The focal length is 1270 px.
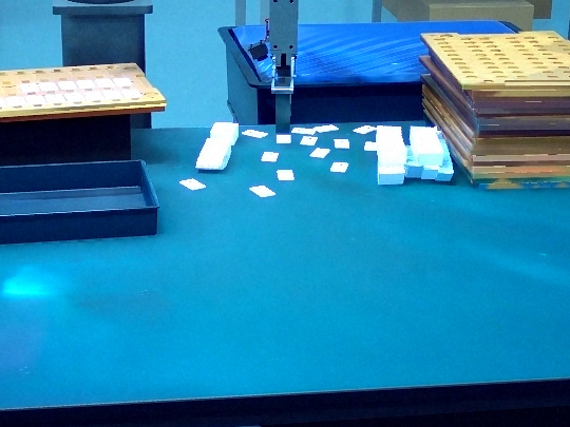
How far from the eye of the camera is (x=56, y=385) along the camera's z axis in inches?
47.64

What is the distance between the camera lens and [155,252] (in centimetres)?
151.9

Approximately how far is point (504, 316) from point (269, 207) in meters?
0.410

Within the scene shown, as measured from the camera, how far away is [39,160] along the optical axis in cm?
176.0

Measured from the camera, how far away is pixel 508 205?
1696mm

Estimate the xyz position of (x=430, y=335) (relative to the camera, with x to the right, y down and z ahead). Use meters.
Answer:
(0.151, 0.127, 1.326)

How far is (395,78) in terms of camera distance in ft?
7.011

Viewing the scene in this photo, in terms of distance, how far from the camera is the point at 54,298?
1.391 metres

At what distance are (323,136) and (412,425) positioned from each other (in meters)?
0.689

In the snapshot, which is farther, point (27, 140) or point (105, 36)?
point (105, 36)

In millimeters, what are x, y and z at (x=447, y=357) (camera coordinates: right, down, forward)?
(163, 145, 1281)

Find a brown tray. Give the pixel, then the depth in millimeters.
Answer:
(426, 92), 1980 millimeters

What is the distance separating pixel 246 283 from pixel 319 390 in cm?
25.8

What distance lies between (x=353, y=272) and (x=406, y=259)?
0.078 m

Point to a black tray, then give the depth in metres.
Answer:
[111,186], 1.716 metres

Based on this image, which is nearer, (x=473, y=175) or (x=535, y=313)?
(x=535, y=313)

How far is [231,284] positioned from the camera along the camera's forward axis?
143.8cm

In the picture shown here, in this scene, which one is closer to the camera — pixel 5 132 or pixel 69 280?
pixel 69 280

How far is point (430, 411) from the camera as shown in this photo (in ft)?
4.241
